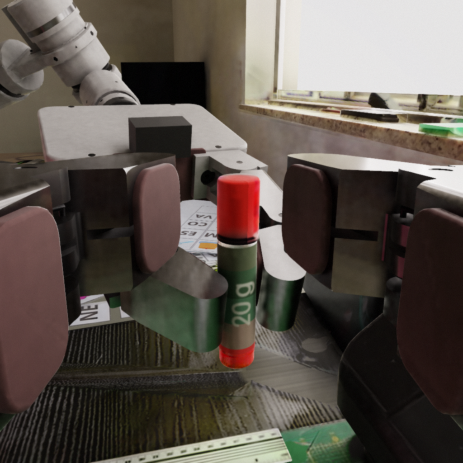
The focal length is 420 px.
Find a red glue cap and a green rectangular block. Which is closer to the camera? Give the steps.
Red glue cap: pixel (234, 205), depth: about 18.7 cm
Green rectangular block: pixel (453, 128), depth: about 41.9 cm
Comparison: 18.7 < 41.9
Closer to the camera: red glue cap
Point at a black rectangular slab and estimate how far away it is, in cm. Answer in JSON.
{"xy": [382, 117], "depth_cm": 57.0}
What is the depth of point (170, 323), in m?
0.20
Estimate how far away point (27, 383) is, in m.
0.06
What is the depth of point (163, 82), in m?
1.65
